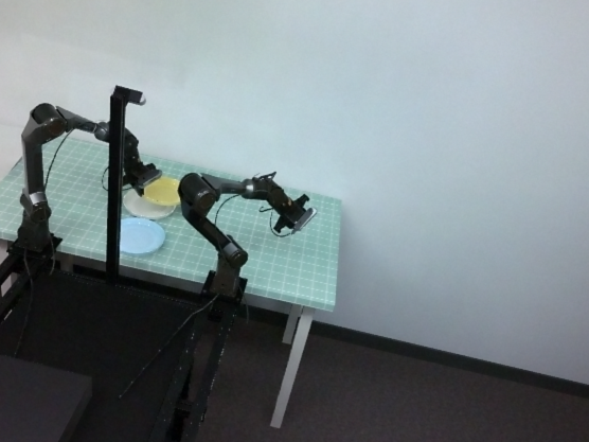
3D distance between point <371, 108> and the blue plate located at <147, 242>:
3.0 ft
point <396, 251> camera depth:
8.1 ft
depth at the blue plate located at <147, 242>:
6.3 ft
